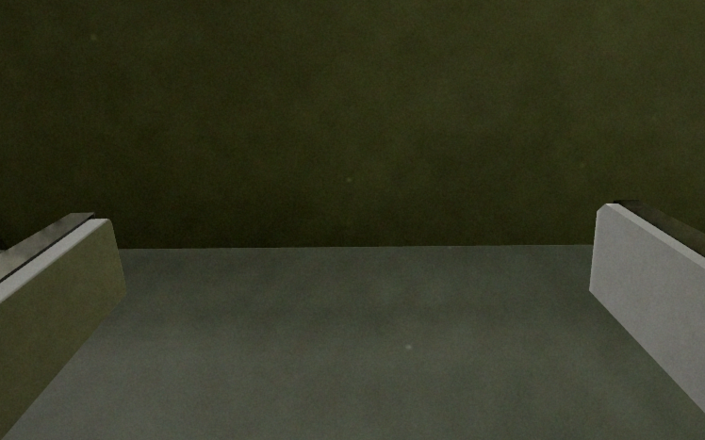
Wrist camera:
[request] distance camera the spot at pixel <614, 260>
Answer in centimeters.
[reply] 7.4 centimetres
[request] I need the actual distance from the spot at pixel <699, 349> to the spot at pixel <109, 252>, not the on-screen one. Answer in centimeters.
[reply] 8.4 centimetres
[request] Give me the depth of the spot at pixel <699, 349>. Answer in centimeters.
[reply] 5.6 centimetres
